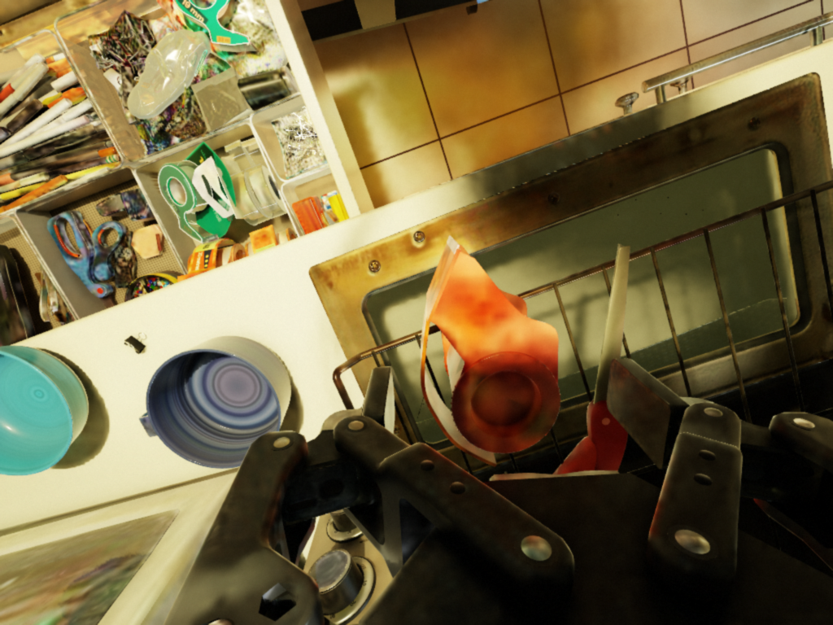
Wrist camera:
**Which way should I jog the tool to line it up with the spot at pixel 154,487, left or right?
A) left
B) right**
A) left

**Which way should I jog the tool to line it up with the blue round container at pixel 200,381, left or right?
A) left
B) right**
A) left

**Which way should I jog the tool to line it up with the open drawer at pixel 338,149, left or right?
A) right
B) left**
B) left

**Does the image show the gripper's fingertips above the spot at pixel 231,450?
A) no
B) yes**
B) yes

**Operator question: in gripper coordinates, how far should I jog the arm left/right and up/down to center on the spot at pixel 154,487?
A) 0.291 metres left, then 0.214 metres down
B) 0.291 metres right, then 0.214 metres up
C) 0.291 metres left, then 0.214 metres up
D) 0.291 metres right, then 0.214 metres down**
A) 0.291 metres left, then 0.214 metres down

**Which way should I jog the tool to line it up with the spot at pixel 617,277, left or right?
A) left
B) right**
B) right

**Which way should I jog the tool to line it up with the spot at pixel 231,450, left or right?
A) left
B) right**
A) left

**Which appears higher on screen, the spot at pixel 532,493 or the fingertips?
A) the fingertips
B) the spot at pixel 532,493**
A) the fingertips

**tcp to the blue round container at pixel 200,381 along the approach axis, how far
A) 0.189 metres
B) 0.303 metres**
A) 0.189 metres

